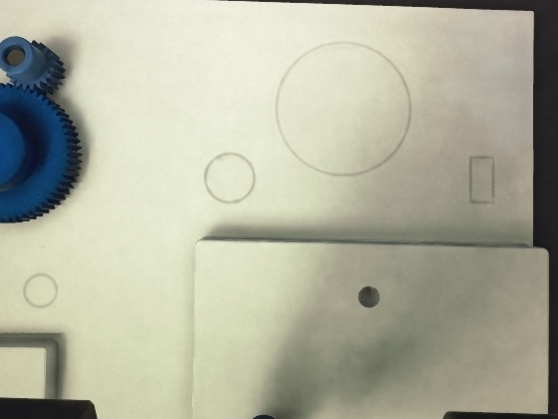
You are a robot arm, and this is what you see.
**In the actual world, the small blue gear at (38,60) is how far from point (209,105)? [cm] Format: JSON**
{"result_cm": 7.3}

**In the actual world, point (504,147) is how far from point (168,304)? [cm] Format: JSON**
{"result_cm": 17.2}

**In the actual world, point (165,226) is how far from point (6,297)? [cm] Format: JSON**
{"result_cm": 7.9}

